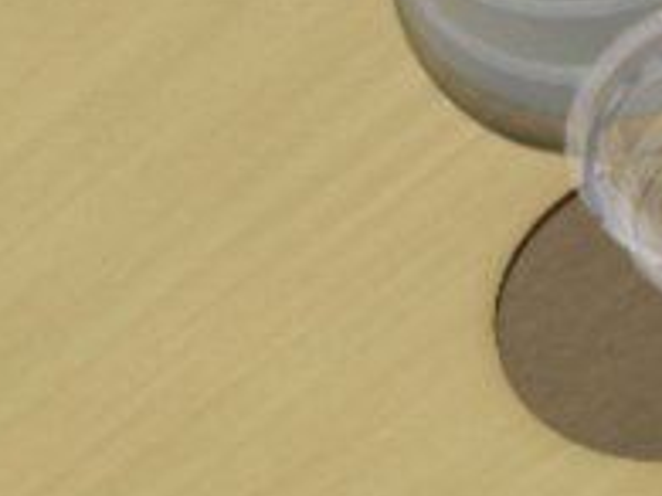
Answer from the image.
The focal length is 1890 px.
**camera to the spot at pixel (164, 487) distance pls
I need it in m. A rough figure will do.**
0.51

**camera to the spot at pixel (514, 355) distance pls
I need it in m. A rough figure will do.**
0.49

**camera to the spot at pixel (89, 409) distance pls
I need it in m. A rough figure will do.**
0.50

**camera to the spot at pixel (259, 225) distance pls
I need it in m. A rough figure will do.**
0.46

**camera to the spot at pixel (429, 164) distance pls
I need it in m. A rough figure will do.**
0.46

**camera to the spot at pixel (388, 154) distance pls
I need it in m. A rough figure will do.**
0.45

